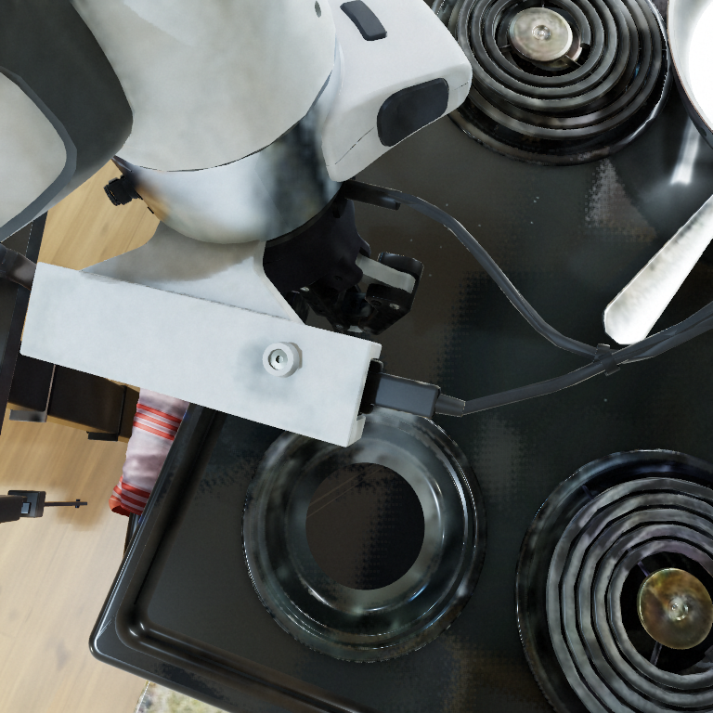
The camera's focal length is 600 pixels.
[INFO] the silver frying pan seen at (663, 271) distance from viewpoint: 39.4cm
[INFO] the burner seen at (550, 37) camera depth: 51.9cm
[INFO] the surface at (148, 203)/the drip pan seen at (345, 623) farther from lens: The drip pan seen at (345, 623)
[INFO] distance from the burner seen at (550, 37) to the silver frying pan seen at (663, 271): 25.5cm
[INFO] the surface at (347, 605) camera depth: 45.8cm
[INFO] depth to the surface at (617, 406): 47.5cm
